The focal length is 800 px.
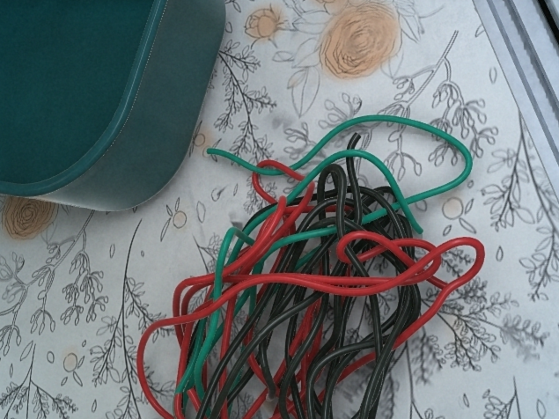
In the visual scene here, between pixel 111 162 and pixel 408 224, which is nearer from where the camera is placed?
pixel 408 224

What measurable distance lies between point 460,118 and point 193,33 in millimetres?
133

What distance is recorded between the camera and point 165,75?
1.199 ft

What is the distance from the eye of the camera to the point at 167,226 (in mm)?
397

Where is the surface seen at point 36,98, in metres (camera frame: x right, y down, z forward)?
(-0.141, -0.065, 0.468)

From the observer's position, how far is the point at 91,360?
0.393 metres

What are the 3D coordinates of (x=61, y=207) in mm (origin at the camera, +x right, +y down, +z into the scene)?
(-118, -1, 435)

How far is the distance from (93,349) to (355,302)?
13.9cm

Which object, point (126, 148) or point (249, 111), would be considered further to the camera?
point (249, 111)

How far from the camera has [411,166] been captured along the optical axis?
0.345 m

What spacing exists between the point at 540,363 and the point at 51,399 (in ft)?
0.772

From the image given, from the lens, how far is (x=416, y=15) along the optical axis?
14.48 inches

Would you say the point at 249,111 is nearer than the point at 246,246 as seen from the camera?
No

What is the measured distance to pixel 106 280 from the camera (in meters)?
0.405

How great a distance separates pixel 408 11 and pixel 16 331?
257mm

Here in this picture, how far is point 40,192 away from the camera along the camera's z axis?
0.349m

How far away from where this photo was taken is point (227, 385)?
298mm
